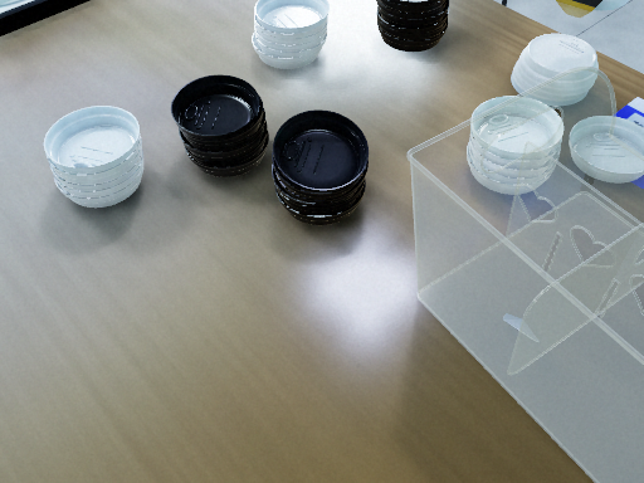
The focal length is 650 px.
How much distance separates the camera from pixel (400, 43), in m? 0.74 m
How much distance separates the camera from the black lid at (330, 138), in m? 0.59 m
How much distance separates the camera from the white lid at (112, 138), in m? 0.60 m
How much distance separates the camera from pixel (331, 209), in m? 0.57 m
